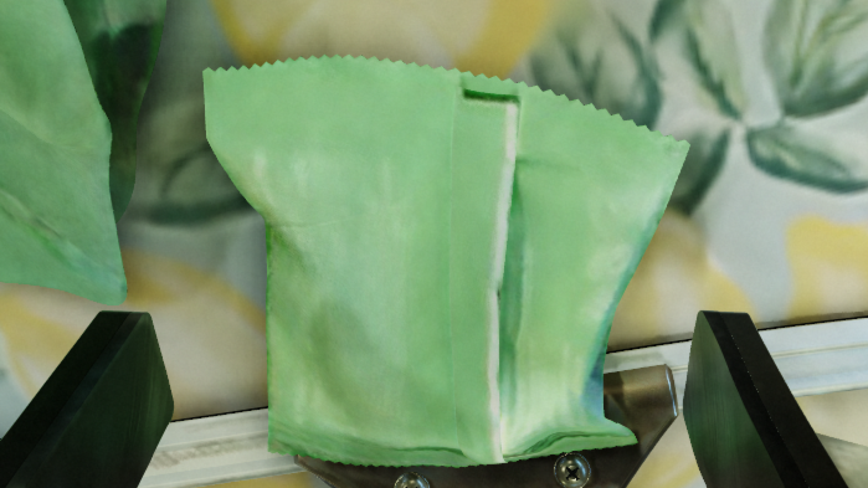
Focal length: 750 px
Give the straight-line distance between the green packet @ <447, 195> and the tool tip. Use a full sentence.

The straight-line distance between the gripper tips and the green packet @ <447, 195> is 2 cm.

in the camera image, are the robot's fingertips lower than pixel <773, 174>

Yes.

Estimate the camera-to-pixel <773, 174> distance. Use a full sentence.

Seen from the camera, pixel <773, 174> lies at a depth of 17 cm.

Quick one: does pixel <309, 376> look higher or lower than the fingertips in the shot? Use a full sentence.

Pixel <309, 376> is lower in the shot.

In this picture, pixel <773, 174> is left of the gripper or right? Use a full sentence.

The lateral correction needed for pixel <773, 174> is to the right.

